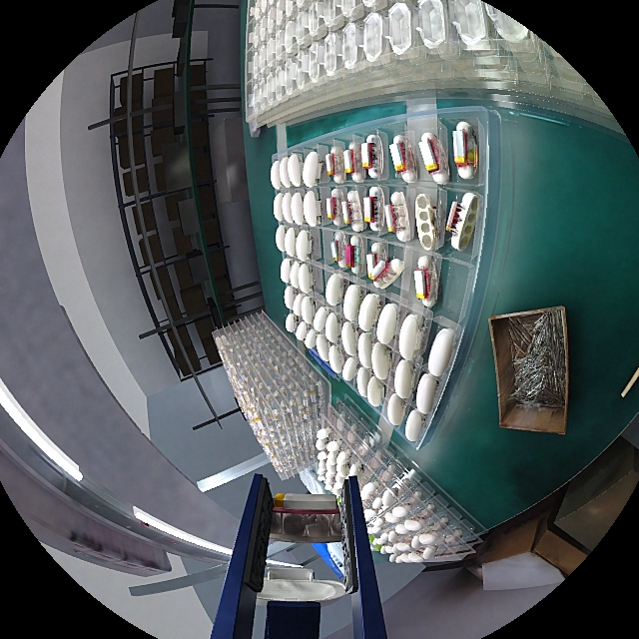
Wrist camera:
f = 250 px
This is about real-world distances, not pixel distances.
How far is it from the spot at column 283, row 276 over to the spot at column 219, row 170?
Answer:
Just about 1.442 meters.
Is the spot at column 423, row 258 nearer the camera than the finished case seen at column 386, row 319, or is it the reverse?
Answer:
That's the spot at column 423, row 258.
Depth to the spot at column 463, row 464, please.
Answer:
Somewhere near 0.302 meters.
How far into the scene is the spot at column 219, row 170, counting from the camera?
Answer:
Roughly 1.422 meters from the viewpoint.
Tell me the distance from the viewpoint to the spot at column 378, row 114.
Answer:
Its depth is about 0.230 meters.
